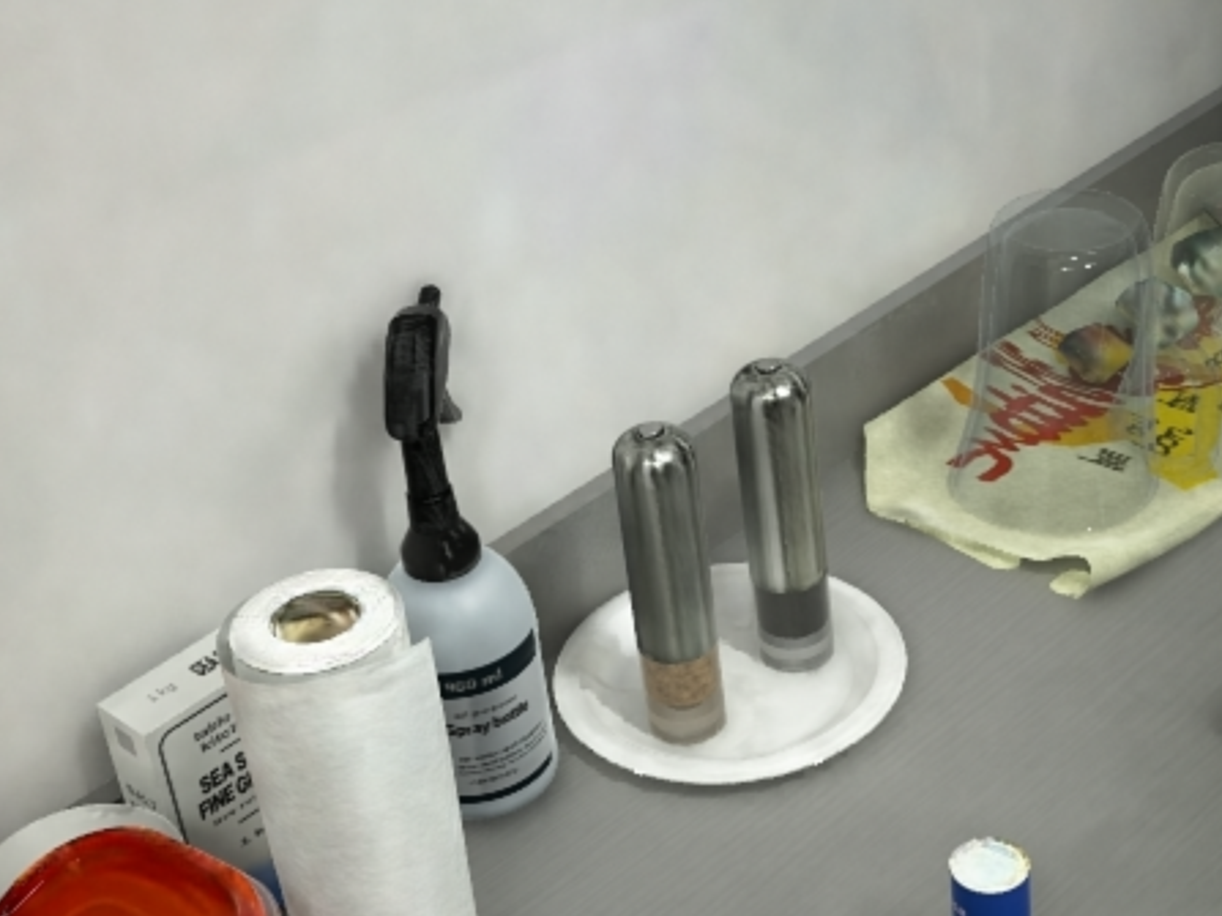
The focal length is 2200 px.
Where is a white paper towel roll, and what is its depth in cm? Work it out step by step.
Pixel: (332, 668)
Edge pixels: (251, 774), (448, 735)
Size in the image = sqrt((448 - 251)**2 + (774 - 735)**2) = 201 px
Actual size ~ 9.5 cm
Depth = focal length * actual size / size in the image = 2200 * 9.5 / 201 = 104.0 cm
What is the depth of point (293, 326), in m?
1.24
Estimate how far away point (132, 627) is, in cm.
122.5
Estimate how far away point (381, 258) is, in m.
1.27
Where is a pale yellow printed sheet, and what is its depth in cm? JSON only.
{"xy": [919, 438], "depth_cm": 162.0}
